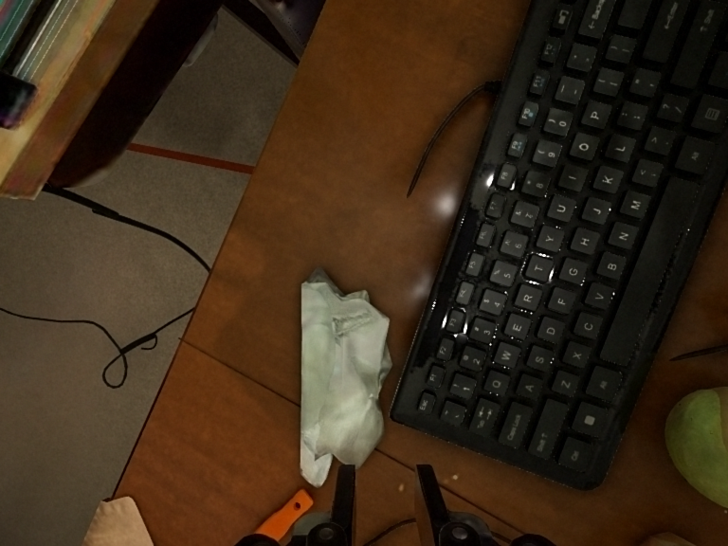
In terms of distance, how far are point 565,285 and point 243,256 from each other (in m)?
0.228

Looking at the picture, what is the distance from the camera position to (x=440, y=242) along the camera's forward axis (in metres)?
0.274

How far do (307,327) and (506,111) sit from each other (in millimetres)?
195

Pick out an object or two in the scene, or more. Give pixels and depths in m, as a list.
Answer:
- thick black cord (103, 209): 0.441 m
- orange-handled spatula (287, 515): 0.298 m
- white crumpled cloth (340, 402): 0.286 m

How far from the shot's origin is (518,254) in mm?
241

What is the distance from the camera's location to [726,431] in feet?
0.650

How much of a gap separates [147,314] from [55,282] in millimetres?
361

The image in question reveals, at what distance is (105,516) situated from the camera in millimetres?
341

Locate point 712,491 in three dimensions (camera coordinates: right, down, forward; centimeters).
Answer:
(18.0, 11.3, 20.3)

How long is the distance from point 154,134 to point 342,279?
3.860 ft

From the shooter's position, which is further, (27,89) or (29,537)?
(29,537)

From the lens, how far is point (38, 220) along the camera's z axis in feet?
4.261

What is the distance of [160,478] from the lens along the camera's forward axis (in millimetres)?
331

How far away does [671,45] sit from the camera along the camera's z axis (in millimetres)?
222

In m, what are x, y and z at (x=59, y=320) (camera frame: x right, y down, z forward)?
(-0.999, 0.157, 1.288)

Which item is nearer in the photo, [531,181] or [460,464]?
[531,181]

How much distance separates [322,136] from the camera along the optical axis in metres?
0.289

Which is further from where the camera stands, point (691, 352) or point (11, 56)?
point (11, 56)
